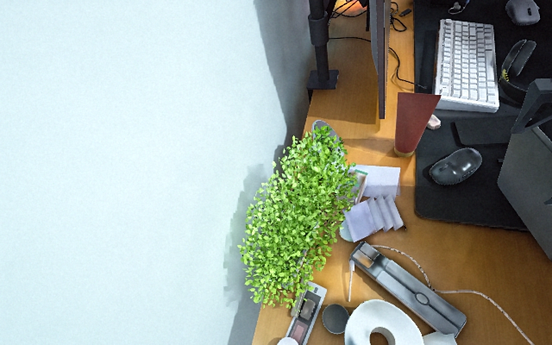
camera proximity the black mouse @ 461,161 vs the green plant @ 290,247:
the green plant
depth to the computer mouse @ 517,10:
32 in
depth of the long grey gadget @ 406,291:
19 in
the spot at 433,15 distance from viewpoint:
36 in
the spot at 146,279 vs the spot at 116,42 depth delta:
3 in
